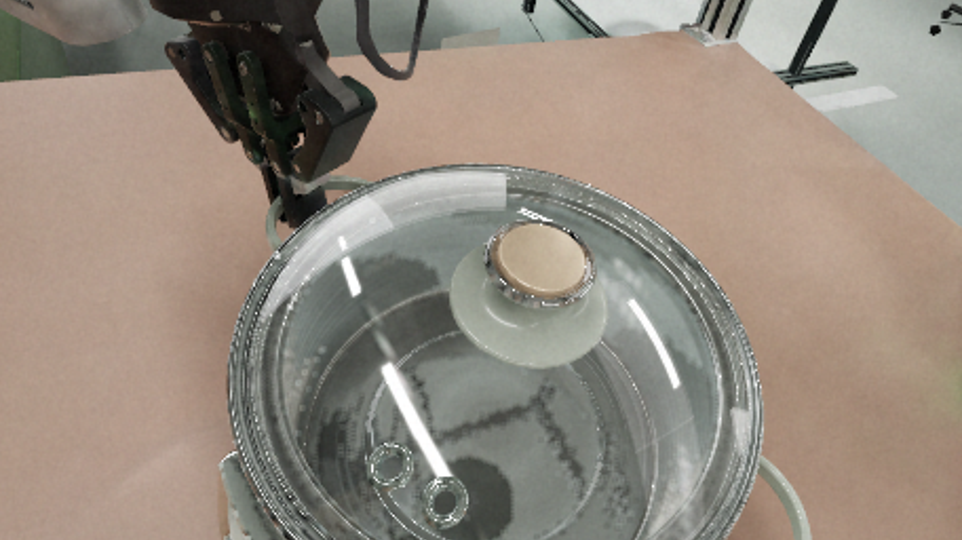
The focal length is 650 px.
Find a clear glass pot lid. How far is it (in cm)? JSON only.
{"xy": [450, 342], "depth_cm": 25.9}
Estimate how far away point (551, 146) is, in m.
0.659
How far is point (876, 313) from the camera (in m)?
0.578
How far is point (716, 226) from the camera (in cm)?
62.0
